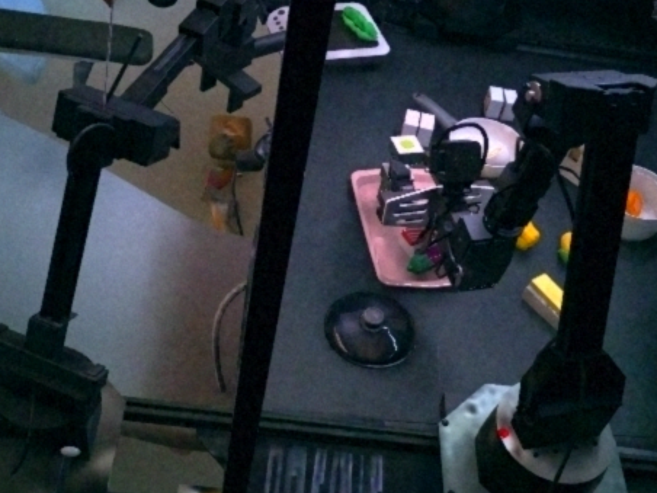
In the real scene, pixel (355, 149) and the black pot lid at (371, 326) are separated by 14.0 inches, point to point.
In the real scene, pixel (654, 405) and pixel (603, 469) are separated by 10.0 inches, point to point.
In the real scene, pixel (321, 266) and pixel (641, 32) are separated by 36.3 inches, point to point.
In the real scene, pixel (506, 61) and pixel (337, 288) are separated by 25.1 inches, point to point.
